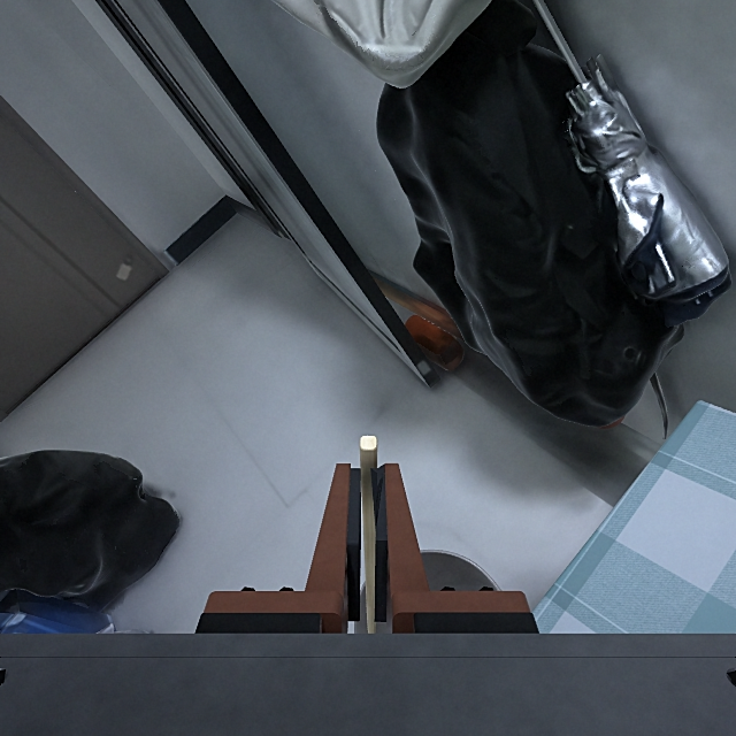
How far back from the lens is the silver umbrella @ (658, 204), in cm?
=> 51.5 cm.
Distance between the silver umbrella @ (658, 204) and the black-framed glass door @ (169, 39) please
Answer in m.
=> 0.870 m.
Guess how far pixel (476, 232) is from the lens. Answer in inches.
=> 21.9 in.
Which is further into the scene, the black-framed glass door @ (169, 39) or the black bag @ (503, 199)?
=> The black-framed glass door.
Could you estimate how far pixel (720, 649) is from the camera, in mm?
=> 109 mm.
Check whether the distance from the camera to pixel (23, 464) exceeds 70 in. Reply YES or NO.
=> NO.
